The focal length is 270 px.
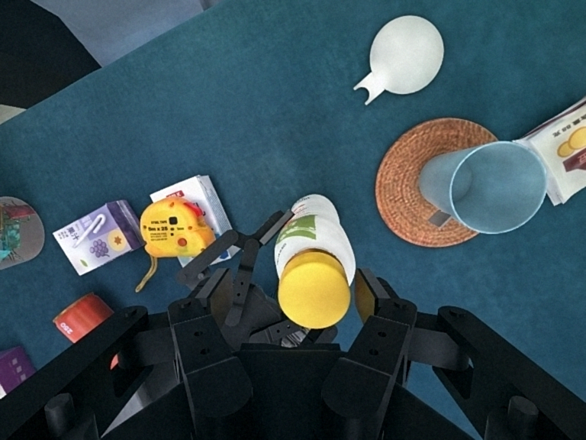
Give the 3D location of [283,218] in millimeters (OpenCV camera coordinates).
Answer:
(-8, -2, 231)

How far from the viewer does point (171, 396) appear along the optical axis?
0.066 metres

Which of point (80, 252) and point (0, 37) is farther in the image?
point (0, 37)

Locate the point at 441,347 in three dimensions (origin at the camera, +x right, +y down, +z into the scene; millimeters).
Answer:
(53, 46, 98)

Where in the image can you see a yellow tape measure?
(174,228)

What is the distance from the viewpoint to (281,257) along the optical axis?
0.610 ft

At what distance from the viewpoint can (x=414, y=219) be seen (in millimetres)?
343

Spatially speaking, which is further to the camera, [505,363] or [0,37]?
[0,37]

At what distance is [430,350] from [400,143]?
27.6 cm

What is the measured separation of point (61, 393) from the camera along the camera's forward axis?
0.067 meters

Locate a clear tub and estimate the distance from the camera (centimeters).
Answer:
(19,233), 35.7 centimeters

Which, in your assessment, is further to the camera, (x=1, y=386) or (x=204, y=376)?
(x=1, y=386)

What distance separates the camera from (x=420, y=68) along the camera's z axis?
1.014ft

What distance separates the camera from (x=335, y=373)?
6.2 centimetres

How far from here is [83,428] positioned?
0.065 metres

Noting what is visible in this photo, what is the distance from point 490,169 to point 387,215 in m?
0.115

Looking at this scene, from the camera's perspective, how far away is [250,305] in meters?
0.223

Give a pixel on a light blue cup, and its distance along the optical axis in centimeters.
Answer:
(481, 174), 30.6 centimeters

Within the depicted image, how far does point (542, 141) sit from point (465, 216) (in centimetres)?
11.7
